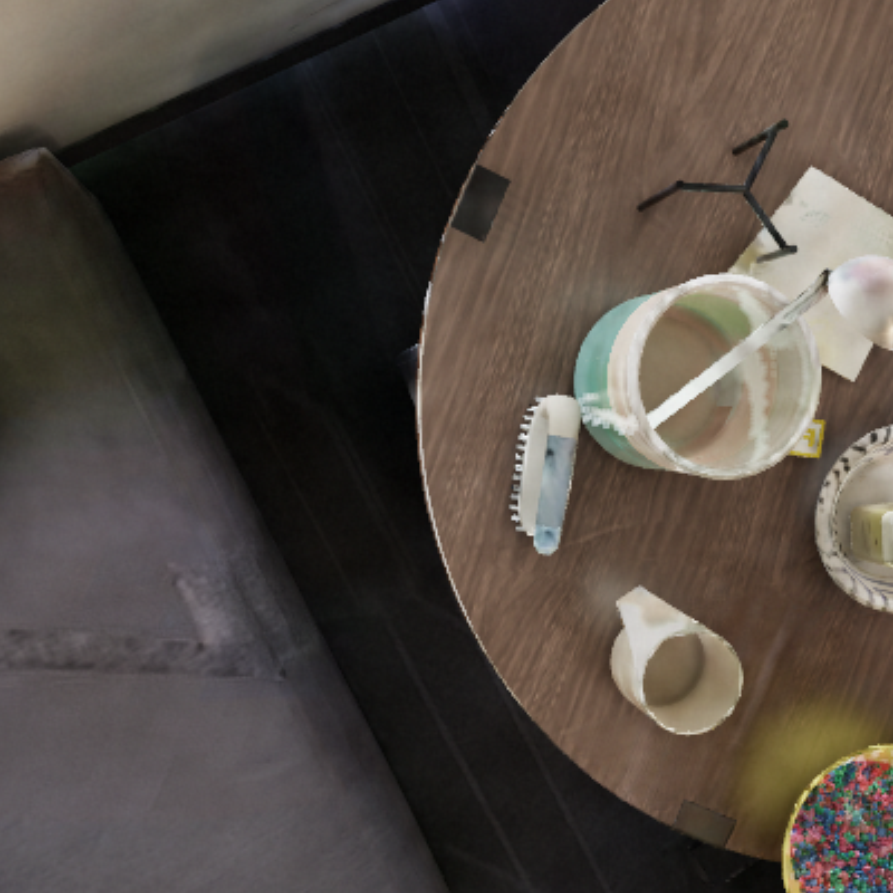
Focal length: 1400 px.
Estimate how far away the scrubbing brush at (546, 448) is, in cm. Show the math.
Physical size ≈ 10.6 cm
Endpoints: (533, 539), (554, 395)
Size in pixels = √((554 − 533)² + (539 − 395)²) = 146 px
Depth = focal length × physical size ÷ size in pixels = 1400 × 10.6 ÷ 146 = 101.6 cm
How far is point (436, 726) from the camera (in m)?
2.13
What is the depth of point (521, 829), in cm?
219.1
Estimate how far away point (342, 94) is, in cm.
195.8
